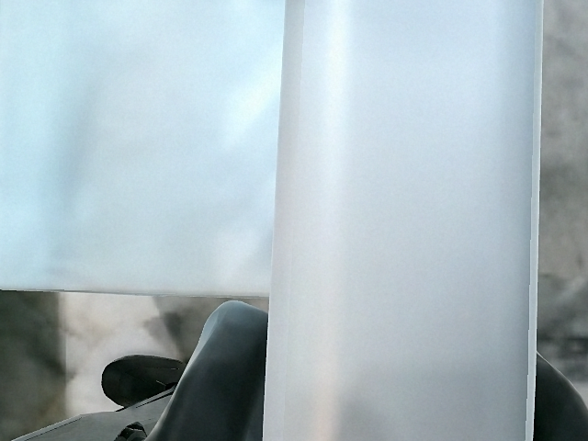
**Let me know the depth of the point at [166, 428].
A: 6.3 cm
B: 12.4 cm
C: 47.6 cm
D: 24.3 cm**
A

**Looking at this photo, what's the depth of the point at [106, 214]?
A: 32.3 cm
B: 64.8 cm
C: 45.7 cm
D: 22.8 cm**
C

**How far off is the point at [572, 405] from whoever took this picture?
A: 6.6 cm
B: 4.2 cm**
A

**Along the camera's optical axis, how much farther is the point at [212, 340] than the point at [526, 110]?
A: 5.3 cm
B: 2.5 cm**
B

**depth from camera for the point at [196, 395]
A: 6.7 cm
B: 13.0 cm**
A

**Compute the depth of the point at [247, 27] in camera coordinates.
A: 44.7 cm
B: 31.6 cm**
A

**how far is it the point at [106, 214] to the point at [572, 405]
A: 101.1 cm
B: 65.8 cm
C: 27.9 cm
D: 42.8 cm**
D

